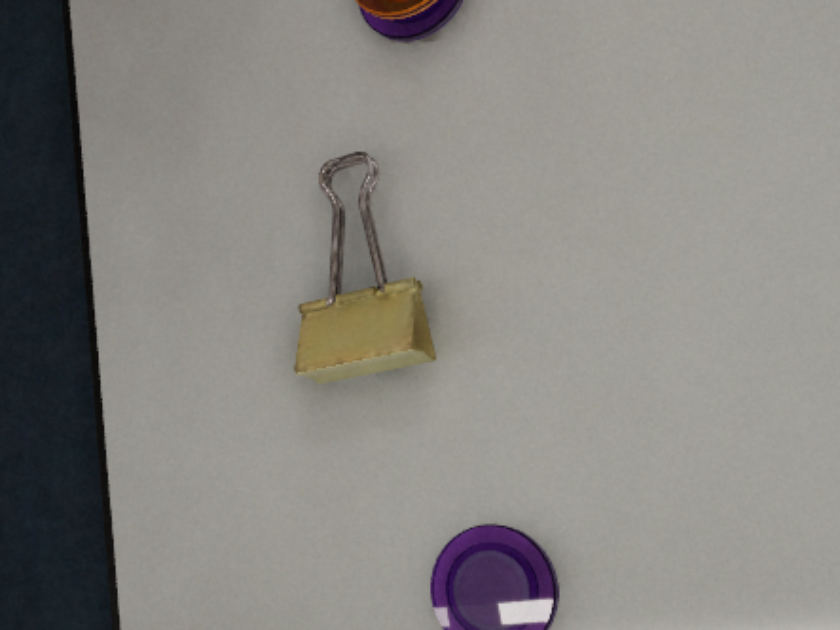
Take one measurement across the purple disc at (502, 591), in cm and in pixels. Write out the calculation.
Actual size ~ 3.0 cm
Endpoints: (430, 591), (558, 591)
Size in pixels = 558 - 430 = 128 px
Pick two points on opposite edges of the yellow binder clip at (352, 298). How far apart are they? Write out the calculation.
Actual size ~ 5.7 cm
Endpoints: (327, 161), (367, 375)
Size in pixels = sqrt((367 - 327)**2 + (375 - 161)**2) = 218 px
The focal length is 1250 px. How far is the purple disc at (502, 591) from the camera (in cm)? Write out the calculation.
Distance from the camera = focal length * actual size / size in pixels = 1250 * 3.0 / 128 = 29.3 cm
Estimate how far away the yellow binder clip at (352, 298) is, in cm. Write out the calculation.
Distance from the camera = focal length * actual size / size in pixels = 1250 * 5.7 / 218 = 32.7 cm
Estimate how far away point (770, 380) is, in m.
0.266
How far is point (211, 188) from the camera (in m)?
0.344
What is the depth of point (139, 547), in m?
0.344
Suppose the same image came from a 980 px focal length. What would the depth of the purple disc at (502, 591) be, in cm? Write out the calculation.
Distance from the camera = focal length * actual size / size in pixels = 980 * 3.0 / 128 = 23.0 cm
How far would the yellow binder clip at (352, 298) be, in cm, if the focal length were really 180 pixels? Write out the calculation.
Distance from the camera = focal length * actual size / size in pixels = 180 * 5.7 / 218 = 4.7 cm
